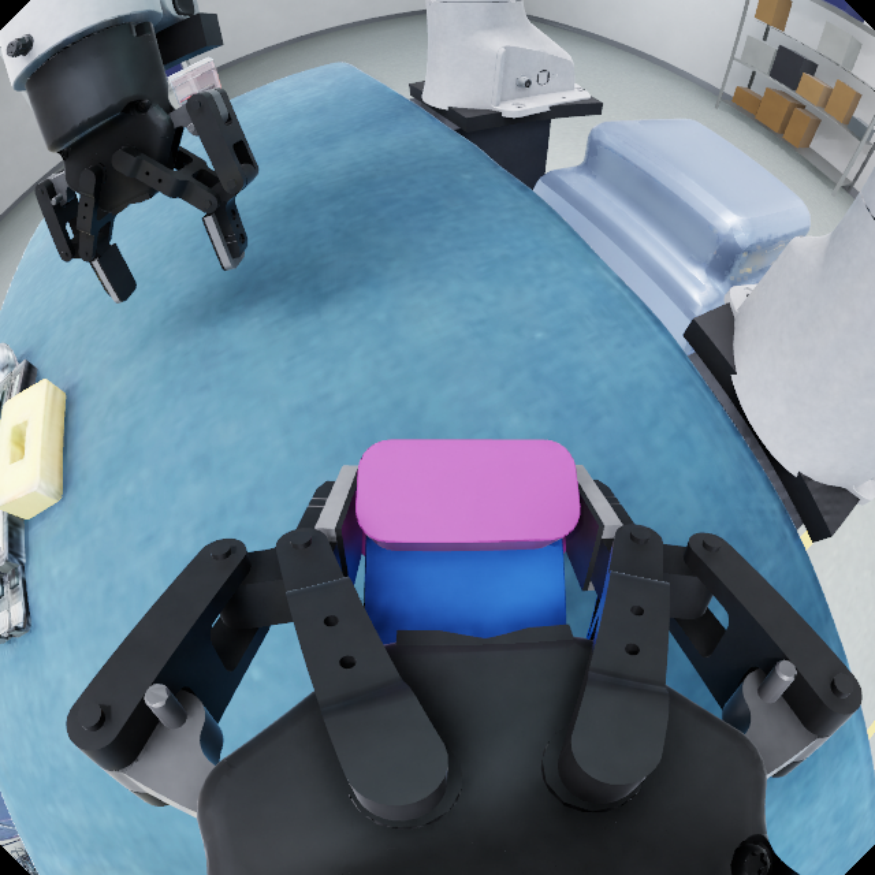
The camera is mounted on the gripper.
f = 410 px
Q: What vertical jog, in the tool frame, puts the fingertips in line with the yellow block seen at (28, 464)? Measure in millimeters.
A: Down by 33 mm.
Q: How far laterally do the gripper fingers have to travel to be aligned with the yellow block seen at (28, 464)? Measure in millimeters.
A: Left by 331 mm.
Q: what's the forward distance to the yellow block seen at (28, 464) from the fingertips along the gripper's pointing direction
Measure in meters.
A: 0.071 m.
